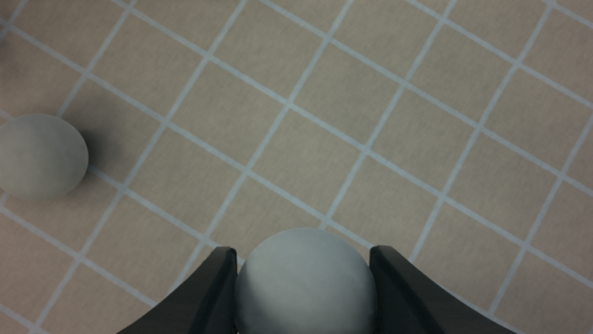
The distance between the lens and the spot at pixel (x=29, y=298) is 8.3 inches.
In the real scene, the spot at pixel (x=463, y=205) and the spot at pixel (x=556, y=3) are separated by 4.8 inches, point to point.
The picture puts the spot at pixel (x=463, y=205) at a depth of 8.7 inches.
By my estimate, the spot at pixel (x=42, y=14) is 8.8 inches from the camera.
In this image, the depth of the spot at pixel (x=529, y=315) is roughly 8.5 inches.
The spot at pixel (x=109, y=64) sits 8.7 inches from the camera.
